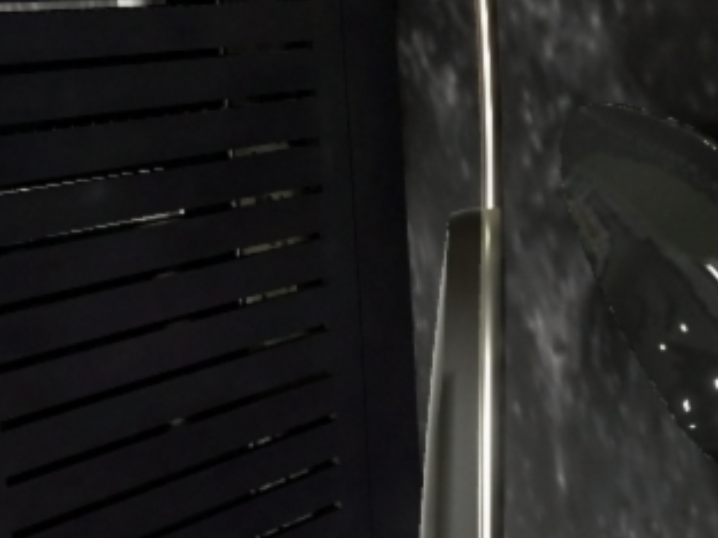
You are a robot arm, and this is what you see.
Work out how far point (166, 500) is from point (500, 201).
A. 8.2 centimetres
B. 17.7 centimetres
B
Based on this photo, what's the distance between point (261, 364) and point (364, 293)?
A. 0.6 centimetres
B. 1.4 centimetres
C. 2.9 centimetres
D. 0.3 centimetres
C
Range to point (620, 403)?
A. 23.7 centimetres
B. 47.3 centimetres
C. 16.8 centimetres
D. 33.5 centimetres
A
